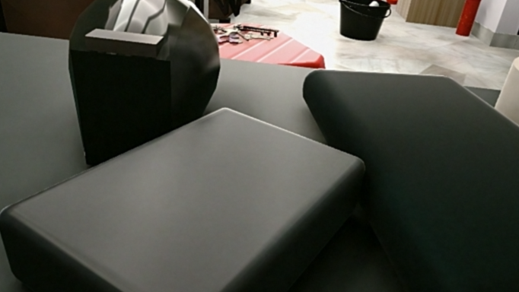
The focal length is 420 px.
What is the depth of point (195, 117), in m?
0.185
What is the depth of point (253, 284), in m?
0.096
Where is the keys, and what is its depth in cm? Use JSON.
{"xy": [271, 30], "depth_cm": 87.2}
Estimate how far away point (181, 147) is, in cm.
14.0
